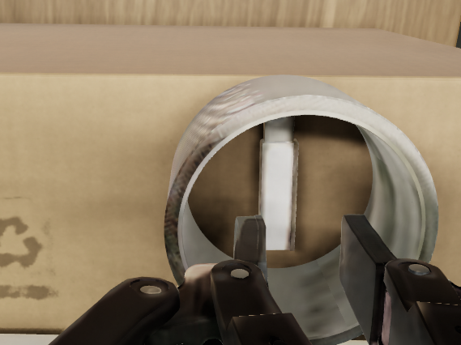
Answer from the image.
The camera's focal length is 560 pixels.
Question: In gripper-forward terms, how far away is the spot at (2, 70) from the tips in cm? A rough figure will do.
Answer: 7 centimeters

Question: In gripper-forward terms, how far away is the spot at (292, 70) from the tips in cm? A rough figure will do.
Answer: 7 centimeters

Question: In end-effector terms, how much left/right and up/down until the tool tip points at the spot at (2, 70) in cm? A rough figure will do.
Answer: 11 centimeters left; 4 centimeters up

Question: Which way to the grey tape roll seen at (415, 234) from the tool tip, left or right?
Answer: right

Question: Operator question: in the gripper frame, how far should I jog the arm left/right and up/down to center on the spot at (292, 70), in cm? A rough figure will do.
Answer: 1 centimeter right; 4 centimeters up

